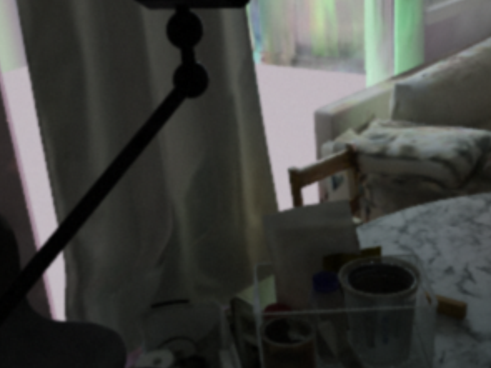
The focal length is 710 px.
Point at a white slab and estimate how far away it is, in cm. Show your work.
Pixel: (310, 230)
Opposite edges: (271, 264), (361, 246)
Apparent size = √((361 − 271)² + (264 − 246)²) = 92 px
Actual size ≈ 14.0 cm
Depth = focal length × actual size / apparent size = 710 × 14.0 / 92 = 108.0 cm
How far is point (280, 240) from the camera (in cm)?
110.1
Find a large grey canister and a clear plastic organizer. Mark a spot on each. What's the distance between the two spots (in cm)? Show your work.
Large grey canister: pixel (373, 300), depth ≈ 99.9 cm
Clear plastic organizer: pixel (293, 340), depth ≈ 103.3 cm
Difference in the image plane ≈ 12.2 cm
Depth difference = 103.3 − 99.9 = 3.4 cm
Distance = √(difference in the image plane² + depth difference²) = √(12.2² + 3.4²) = 12.7 cm
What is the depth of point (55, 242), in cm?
61.4
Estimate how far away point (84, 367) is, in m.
1.665
